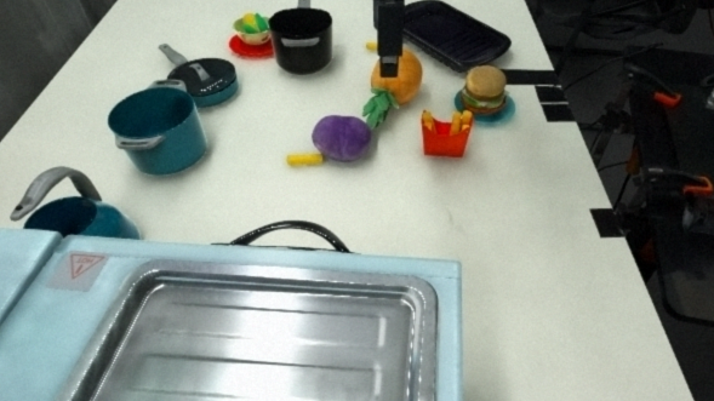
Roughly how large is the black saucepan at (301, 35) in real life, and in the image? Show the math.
Actual span ≈ 10.8 cm
Endpoints: (271, 42), (332, 30)
Span in the image = √((332 - 271)² + (42 - 30)²) = 62 px
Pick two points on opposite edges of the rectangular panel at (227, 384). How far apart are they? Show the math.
Actual span ≈ 22.8 cm
Endpoints: (64, 384), (435, 384)
Span in the image = 435 - 64 = 371 px
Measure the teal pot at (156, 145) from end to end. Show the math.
Actual span ≈ 13.6 cm
Endpoints: (139, 92), (179, 171)
Span in the image = √((179 - 139)² + (171 - 92)²) = 89 px
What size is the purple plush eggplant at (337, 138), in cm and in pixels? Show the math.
Actual span ≈ 8.7 cm
Endpoints: (311, 136), (370, 141)
Span in the image = √((370 - 311)² + (141 - 136)²) = 59 px
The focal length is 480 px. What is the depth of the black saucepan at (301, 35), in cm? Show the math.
Depth = focal length × actual span / span in the image = 480 × 10.8 / 62 = 83.6 cm
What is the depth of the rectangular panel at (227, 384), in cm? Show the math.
Depth = focal length × actual span / span in the image = 480 × 22.8 / 371 = 29.5 cm
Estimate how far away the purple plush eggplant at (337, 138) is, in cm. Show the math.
Depth = focal length × actual span / span in the image = 480 × 8.7 / 59 = 70.8 cm
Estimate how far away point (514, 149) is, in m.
0.76
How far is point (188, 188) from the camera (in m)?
0.69
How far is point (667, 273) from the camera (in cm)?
60.6
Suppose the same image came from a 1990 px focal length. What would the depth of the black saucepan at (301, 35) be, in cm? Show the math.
Depth = focal length × actual span / span in the image = 1990 × 10.8 / 62 = 346.6 cm
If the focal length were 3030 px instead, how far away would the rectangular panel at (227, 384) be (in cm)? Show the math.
Depth = focal length × actual span / span in the image = 3030 × 22.8 / 371 = 186.2 cm
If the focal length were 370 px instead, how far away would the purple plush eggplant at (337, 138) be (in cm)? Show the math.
Depth = focal length × actual span / span in the image = 370 × 8.7 / 59 = 54.6 cm
